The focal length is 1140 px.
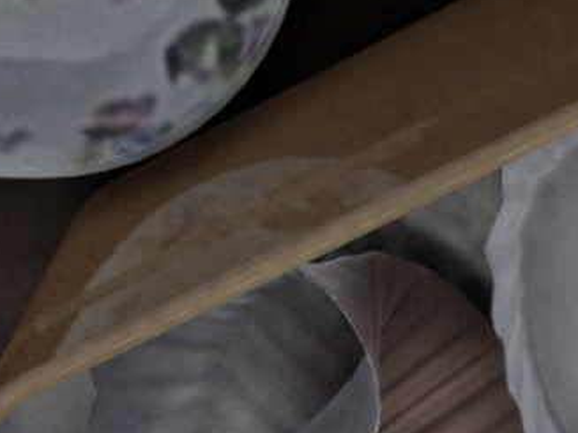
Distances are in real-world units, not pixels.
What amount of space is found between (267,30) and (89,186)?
0.037 meters

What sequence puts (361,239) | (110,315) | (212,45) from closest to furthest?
(110,315) < (212,45) < (361,239)

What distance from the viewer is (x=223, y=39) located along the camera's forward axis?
125mm

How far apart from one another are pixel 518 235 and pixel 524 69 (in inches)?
1.44

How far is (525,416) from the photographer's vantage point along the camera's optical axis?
0.112 metres

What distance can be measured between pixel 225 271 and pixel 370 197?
1.4cm

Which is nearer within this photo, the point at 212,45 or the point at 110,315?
the point at 110,315

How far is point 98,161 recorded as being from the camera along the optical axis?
0.425 ft

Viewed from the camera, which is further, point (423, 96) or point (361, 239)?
point (361, 239)

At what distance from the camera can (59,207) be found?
5.86 inches

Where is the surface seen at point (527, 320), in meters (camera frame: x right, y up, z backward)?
(0.029, -0.013, -0.138)

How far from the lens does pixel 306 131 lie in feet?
0.387

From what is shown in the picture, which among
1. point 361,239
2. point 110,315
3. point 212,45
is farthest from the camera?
point 361,239

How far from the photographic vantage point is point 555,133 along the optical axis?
88 mm

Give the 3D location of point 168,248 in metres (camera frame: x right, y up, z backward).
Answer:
(-0.011, -0.003, -0.108)

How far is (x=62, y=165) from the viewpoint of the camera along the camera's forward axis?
13.0cm

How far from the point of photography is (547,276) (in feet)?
0.452

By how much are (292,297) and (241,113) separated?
0.080ft

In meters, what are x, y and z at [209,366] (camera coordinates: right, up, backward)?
(-0.010, -0.019, -0.144)

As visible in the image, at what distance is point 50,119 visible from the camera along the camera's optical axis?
0.130 metres

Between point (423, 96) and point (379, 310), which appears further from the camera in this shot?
point (379, 310)

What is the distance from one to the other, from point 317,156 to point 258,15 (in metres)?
0.022
